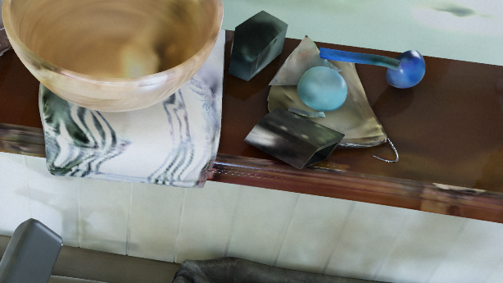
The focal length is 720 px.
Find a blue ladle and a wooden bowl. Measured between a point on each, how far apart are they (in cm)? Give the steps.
Blue ladle: at (406, 65), depth ≈ 98.4 cm
Wooden bowl: at (102, 44), depth ≈ 103.6 cm
Gap across the image ≈ 42.0 cm
Depth gap = 103.6 - 98.4 = 5.2 cm
Straight-line distance = √(gap across the image² + depth gap²) = √(42.0² + 5.2²) = 42.3 cm
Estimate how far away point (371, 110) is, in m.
0.986
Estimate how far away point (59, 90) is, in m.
0.865
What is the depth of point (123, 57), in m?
1.021
